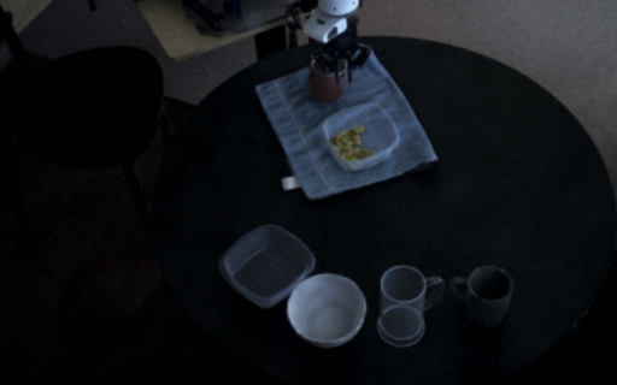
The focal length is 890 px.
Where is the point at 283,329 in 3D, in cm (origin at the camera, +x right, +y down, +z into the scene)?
(-5.1, 28.2, 184.2)

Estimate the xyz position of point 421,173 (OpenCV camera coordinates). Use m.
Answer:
(0.264, -0.044, 2.093)

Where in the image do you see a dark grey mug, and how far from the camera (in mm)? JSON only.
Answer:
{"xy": [486, 306], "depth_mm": 1743}

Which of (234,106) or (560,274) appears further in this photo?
(234,106)

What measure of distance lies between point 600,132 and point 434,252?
1460 mm

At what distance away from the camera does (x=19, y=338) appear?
2.728 metres

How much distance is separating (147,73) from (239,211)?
35.75 inches

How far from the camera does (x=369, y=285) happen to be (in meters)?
1.900

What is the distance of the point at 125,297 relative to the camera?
9.201 feet

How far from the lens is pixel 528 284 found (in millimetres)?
1884

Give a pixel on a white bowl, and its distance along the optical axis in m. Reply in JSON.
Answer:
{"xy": [310, 308], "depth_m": 1.852}

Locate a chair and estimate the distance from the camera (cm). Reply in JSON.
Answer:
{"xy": [110, 122], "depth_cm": 265.1}

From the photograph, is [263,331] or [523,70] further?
[523,70]

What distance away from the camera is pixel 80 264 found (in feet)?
9.506

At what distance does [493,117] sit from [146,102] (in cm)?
107.4

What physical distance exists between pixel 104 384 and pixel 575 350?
1.340 meters

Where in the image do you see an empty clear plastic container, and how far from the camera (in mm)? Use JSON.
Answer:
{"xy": [268, 280], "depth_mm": 1916}

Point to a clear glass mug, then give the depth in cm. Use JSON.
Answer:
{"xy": [395, 309], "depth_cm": 170.8}

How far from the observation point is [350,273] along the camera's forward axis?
1922mm

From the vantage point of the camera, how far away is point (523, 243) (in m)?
1.952

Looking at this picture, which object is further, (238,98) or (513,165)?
(238,98)

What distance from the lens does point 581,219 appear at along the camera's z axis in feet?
6.519
